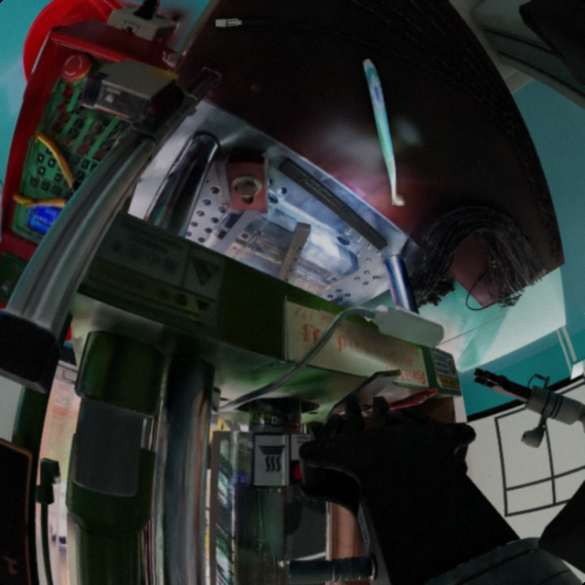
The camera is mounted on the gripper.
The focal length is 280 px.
- the depth at the black cable @ (228, 21)? Tell me briefly.
- The camera is separated from the black cable @ (228, 21) by 6.8 in.
- The dark grey bar @ (366, 229) is it farther from camera than the spot at (115, 220)? (yes/no)
- yes
- What's the camera depth reading for the spot at (137, 234)? Tell me briefly.
- From the viewpoint of this photo, the spot at (137, 234) is 5.9 in away.
- depth check: the spot at (213, 261) beyond the spot at (127, 371)? (yes/no)
- yes
